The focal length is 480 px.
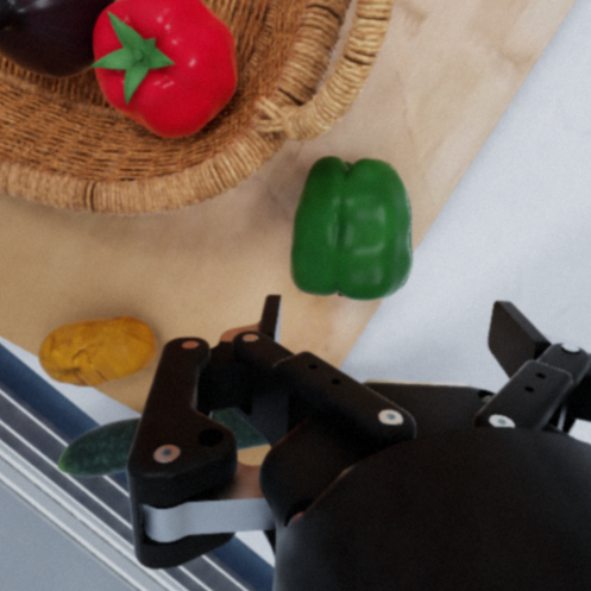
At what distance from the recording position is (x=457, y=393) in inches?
5.31

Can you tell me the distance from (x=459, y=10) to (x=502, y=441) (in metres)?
0.284

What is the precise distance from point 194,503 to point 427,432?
2.21 inches

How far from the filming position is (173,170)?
0.894 ft

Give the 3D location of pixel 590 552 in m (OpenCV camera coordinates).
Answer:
(0.034, 0.030, 0.059)

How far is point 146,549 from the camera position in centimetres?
10.9

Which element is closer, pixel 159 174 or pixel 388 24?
pixel 388 24

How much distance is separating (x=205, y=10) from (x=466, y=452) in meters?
0.261

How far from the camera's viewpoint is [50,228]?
0.376m

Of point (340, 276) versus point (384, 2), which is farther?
point (340, 276)

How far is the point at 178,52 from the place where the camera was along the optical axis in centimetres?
23.8

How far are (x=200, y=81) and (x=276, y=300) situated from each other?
13.9 centimetres

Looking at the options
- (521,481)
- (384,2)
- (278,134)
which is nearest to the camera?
(521,481)

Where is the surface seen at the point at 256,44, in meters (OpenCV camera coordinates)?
(-0.025, -0.163, 0.295)

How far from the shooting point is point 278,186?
33.2cm

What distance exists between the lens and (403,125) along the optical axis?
0.995 feet

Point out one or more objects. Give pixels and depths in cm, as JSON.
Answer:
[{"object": "red tomato", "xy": [162, 54], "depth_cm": 23.5}, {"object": "dark purple eggplant", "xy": [41, 16], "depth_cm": 24.4}, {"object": "green bell pepper", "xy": [343, 207], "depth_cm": 26.3}, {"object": "yellow vegetable", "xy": [69, 356], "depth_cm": 35.4}]

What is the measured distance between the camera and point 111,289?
38.8cm
